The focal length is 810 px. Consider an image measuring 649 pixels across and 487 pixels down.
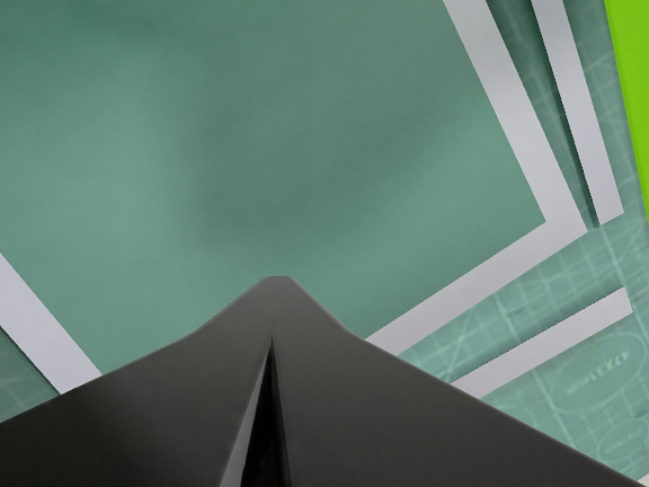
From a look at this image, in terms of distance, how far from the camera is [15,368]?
0.284 metres

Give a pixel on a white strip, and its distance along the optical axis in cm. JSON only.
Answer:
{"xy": [551, 343], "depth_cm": 33.9}

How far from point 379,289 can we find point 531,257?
2.46 inches

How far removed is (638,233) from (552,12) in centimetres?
10.1

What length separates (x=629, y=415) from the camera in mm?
367

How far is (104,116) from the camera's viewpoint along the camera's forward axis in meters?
0.260

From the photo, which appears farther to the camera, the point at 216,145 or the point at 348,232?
the point at 348,232

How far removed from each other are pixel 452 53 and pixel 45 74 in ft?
0.445

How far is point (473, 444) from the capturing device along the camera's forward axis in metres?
0.044

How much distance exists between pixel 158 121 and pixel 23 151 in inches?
1.73

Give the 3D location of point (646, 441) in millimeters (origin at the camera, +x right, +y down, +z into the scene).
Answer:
(146, 90, 376)

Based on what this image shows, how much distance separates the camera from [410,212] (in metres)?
0.301

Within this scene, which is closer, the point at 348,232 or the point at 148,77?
the point at 148,77

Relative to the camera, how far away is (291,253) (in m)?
0.293

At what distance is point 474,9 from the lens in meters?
0.281

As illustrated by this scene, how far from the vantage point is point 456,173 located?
0.985ft

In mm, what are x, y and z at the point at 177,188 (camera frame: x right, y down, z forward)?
(-50, -19, 274)

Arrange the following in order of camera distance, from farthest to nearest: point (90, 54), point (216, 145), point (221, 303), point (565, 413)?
1. point (565, 413)
2. point (221, 303)
3. point (216, 145)
4. point (90, 54)
